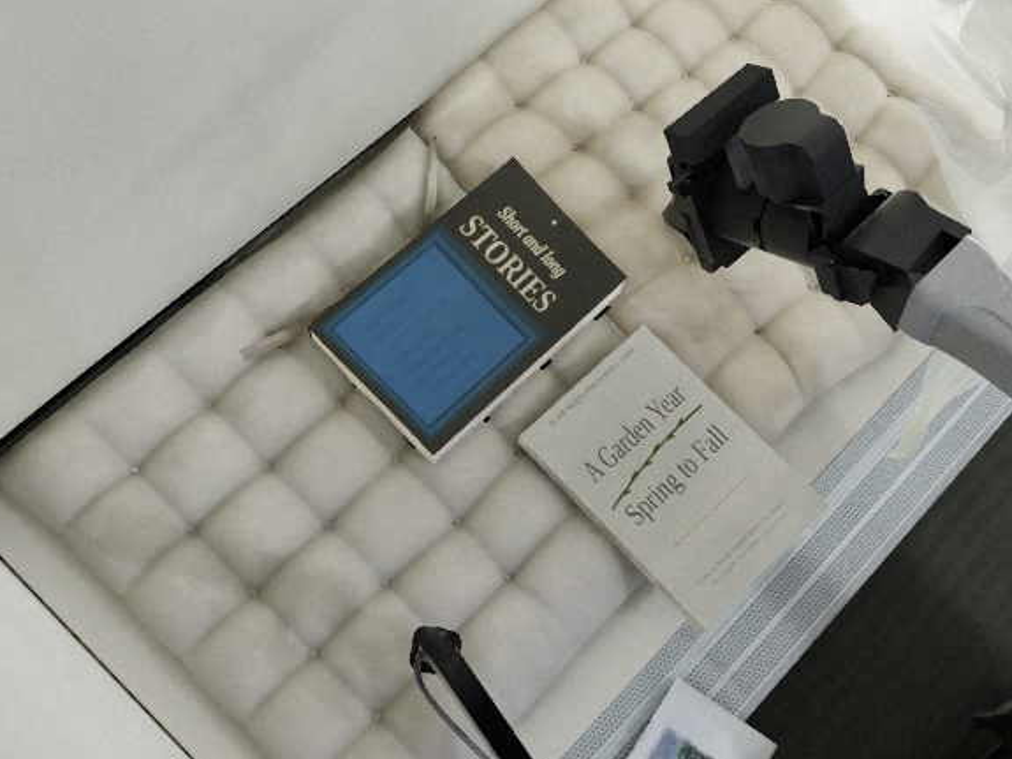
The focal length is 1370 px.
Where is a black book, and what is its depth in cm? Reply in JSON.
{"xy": [449, 324], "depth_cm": 106.4}
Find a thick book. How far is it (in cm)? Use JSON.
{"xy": [650, 441], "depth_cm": 107.1}
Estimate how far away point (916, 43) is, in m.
1.352
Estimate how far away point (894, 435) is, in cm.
142.5
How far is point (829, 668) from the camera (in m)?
1.889
